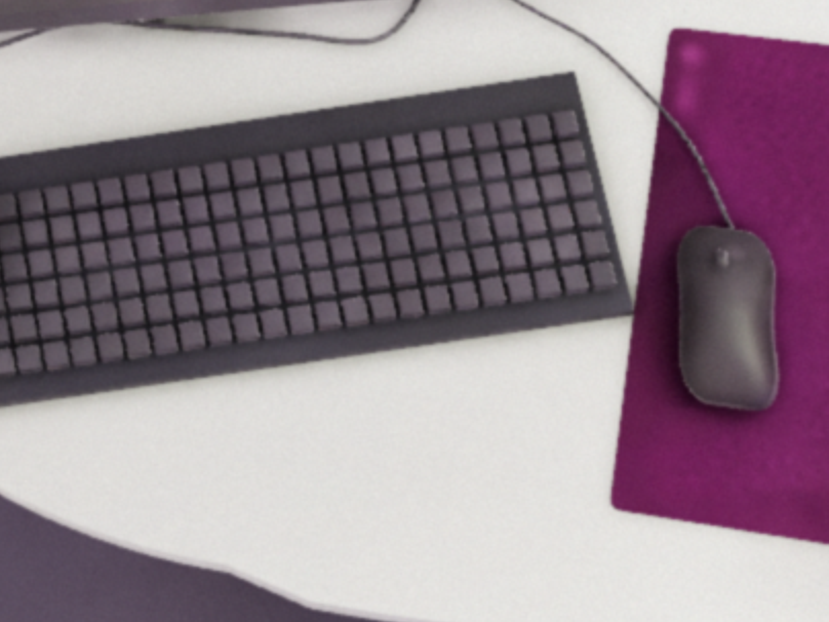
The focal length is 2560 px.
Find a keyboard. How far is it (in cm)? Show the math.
Position in the image: (518, 232)
Edges: (255, 119), (292, 365)
Span in pixels = sqrt((292 - 255)^2 + (365 - 119)^2) = 249 px
True span ≈ 17.7 cm
Depth = focal length * true span / span in pixels = 2560 * 17.7 / 249 = 182.0 cm
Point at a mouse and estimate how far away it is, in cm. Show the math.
Position in the image: (739, 343)
Edges: (725, 228), (729, 406)
Span in pixels = sqrt((729 - 725)^2 + (406 - 228)^2) = 178 px
True span ≈ 12.4 cm
Depth = focal length * true span / span in pixels = 2560 * 12.4 / 178 = 178.3 cm
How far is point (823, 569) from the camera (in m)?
1.65
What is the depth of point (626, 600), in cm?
165.9
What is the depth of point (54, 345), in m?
1.75
